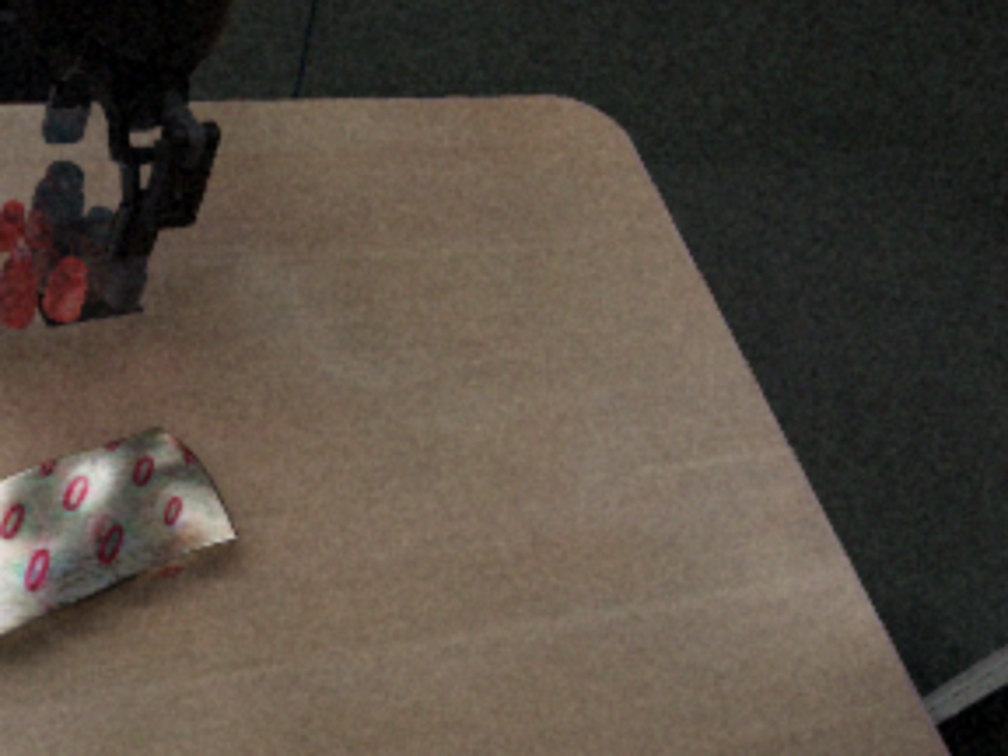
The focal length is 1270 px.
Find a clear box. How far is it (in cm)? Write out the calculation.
Position in the image: (29, 243)
Endpoints: (25, 112), (61, 328)
Size in the image = √((61 − 25)² + (328 − 112)²) = 219 px
True size ≈ 11.3 cm
Depth = focal length × true size / size in the image = 1270 × 11.3 / 219 = 65.5 cm
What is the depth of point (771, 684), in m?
0.75
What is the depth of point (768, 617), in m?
0.77
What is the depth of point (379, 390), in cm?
80.1
